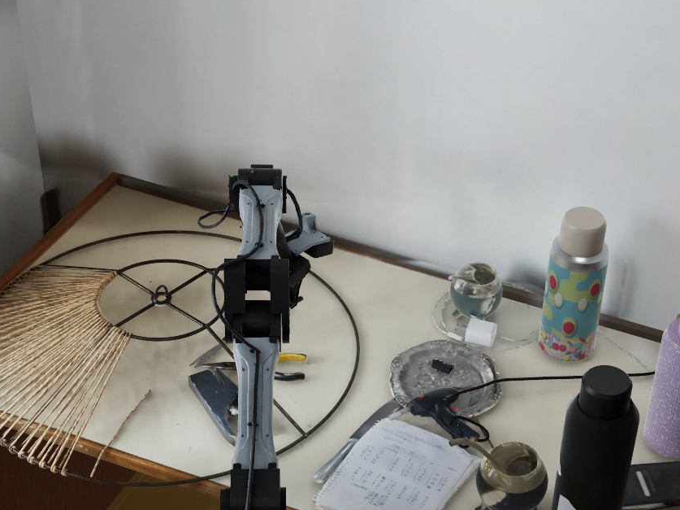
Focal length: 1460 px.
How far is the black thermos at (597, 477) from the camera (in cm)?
200.8
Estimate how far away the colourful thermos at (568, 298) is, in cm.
234.1
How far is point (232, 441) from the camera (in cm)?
221.4
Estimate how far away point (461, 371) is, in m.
2.386
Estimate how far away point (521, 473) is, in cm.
208.3
